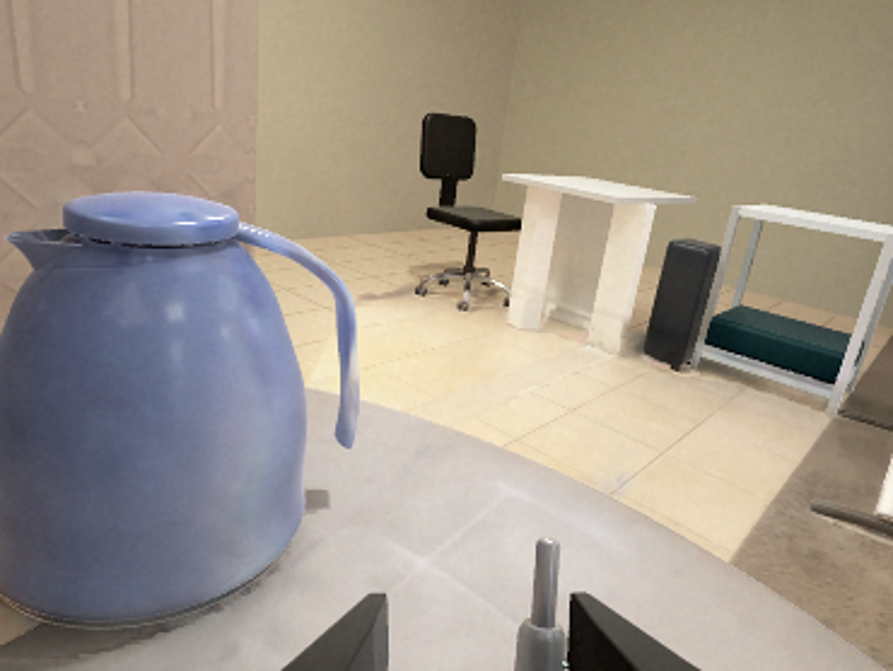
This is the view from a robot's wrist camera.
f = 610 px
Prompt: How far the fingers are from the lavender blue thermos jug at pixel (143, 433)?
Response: 0.183 m.

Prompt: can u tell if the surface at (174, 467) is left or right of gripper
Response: Left.

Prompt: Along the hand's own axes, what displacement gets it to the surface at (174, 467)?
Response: Left 0.114 m, down 0.036 m, forward 0.138 m.

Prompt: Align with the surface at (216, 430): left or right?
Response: Left.

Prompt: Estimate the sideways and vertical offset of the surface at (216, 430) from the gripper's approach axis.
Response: Left 0.101 m, down 0.025 m.

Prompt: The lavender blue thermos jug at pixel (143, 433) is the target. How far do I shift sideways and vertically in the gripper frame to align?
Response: Left 0.123 m, down 0.020 m.

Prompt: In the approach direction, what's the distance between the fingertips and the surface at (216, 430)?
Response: 0.148 m.

